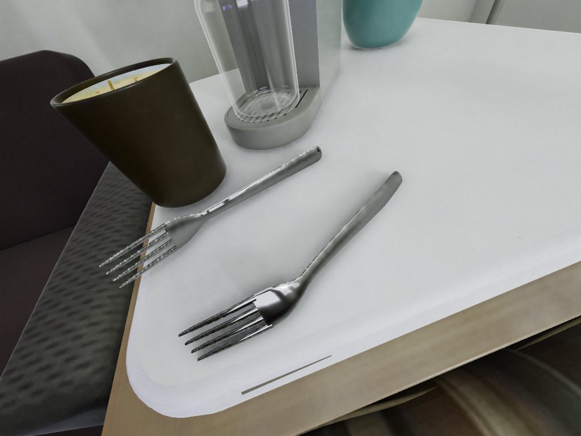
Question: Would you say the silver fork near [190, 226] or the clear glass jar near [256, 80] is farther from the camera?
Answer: The clear glass jar is farther.

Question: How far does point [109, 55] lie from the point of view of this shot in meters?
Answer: The depth is 0.559 m.

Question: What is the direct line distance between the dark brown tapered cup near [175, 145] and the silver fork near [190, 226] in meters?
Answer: Straight line: 0.063 m.

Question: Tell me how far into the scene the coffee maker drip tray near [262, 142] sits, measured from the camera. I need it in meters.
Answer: Close to 0.228 m.

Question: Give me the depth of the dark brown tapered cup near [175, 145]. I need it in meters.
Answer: Looks like 0.156 m.

